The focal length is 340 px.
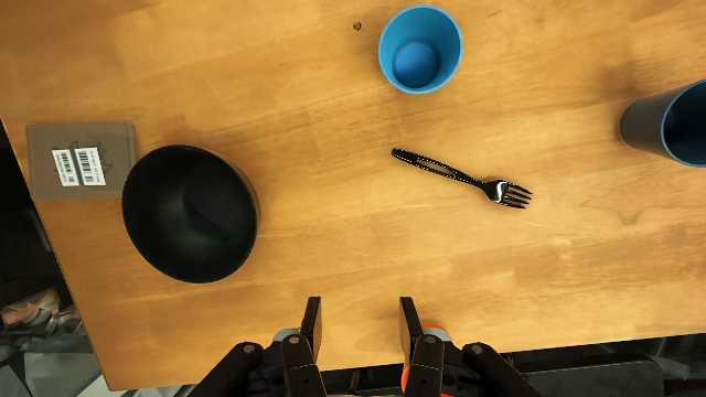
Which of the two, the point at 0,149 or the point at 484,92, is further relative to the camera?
the point at 0,149

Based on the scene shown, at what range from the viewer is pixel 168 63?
44.0 cm

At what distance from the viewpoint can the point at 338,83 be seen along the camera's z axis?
41.8cm

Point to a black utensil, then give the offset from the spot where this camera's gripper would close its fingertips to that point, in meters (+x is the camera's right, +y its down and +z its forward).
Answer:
(500, 186), offset (0.169, -0.079, 0.207)

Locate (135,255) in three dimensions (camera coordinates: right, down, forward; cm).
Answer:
(-32.2, 8.4, 50.9)

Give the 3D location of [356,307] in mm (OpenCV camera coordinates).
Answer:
(5, 151, 480)

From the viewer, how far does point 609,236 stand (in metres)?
0.415

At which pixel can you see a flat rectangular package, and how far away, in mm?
(74,162), 463 mm

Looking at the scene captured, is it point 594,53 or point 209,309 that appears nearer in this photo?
point 594,53

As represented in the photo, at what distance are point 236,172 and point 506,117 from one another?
318 millimetres

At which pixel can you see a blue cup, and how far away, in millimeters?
(425,47), 393 millimeters

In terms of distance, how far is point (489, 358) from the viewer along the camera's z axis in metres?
0.140

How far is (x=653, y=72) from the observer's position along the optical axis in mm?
372

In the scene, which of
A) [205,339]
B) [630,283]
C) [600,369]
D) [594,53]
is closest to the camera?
[594,53]

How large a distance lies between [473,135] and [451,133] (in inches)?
1.01

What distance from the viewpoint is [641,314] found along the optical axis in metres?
0.429

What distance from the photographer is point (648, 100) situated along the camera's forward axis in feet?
1.127

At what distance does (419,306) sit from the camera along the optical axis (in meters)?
0.467

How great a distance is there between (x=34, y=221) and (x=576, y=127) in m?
1.869

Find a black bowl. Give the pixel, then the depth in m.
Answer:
(181, 220), 0.476 m

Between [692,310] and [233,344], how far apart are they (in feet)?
1.998
